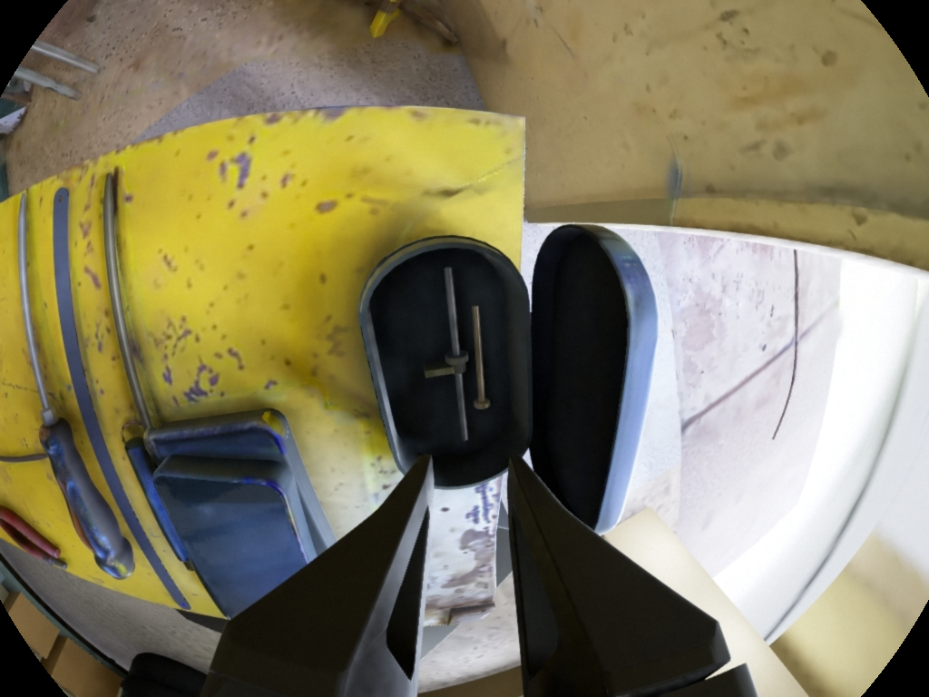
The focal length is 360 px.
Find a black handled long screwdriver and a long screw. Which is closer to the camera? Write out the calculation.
Black handled long screwdriver: at (108, 191), depth: about 9.6 cm
Long screw: at (482, 405), depth: about 15.7 cm
Compare the depths: 9.6 < 15.7
Closer to the camera: black handled long screwdriver
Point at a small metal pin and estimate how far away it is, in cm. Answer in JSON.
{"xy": [435, 369], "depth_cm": 14.7}
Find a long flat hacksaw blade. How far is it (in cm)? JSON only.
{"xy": [123, 504], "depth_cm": 14.5}
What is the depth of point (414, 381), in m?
0.155
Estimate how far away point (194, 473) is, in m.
0.119
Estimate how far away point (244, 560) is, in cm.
13.5
